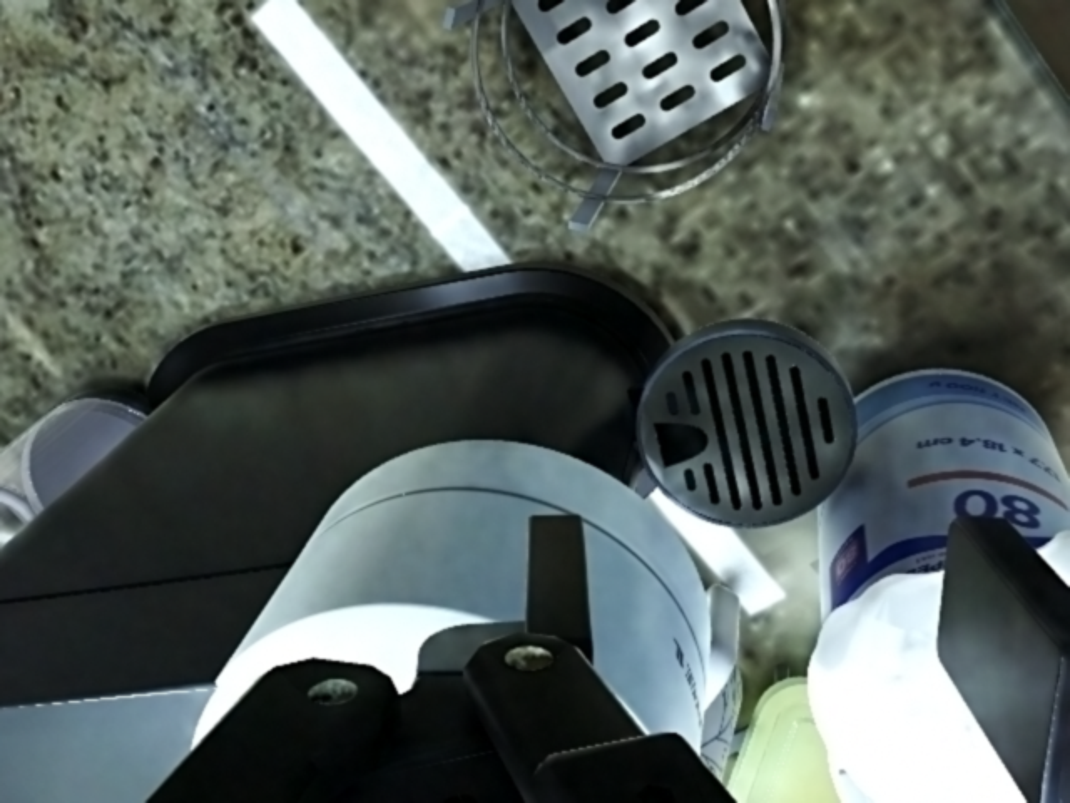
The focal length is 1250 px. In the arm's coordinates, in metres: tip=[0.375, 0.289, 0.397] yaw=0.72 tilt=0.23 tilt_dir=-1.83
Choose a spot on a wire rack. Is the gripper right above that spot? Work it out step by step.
Wire rack: pixel (534, 19)
Spot straight below the gripper: (779, 85)
Gap right in the image: about -0.103 m
Gap up in the image: about 0.019 m
Image right, in the arm's axes = (cos(yaw), sin(yaw)) = (cos(0.72), sin(0.72)) = (0.752, 0.659)
Image up, in the arm's axes = (-sin(yaw), cos(yaw)) = (-0.659, 0.752)
Move = gap right * image right + gap up * image up = -0.103 * (0.752, 0.659) + 0.019 * (-0.659, 0.752) = (-0.090, -0.054) m
New position = tip + move = (0.375, 0.289) + (-0.090, -0.054) = (0.285, 0.235) m
Distance to move = sqrt((-0.090)^2 + (-0.054)^2) = 0.105 m
Lined up (within 0.02 m)? 0.105 >= 0.02, so no
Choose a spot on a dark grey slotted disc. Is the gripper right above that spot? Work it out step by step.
Dark grey slotted disc: pixel (749, 464)
Spot straight below the gripper: (779, 85)
Gap right in the image: about 0.001 m
Gap up in the image: about -0.152 m
Image right, in the arm's axes = (cos(yaw), sin(yaw)) = (cos(0.72), sin(0.72)) = (0.752, 0.659)
Image up, in the arm's axes = (-sin(yaw), cos(yaw)) = (-0.659, 0.752)
Move = gap right * image right + gap up * image up = 0.001 * (0.752, 0.659) + (-0.152) * (-0.659, 0.752) = (0.101, -0.114) m
New position = tip + move = (0.375, 0.289) + (0.101, -0.114) = (0.476, 0.175) m
Distance to move = sqrt(0.101^2 + (-0.114)^2) = 0.152 m
Lined up (within 0.02 m)? 0.152 >= 0.02, so no
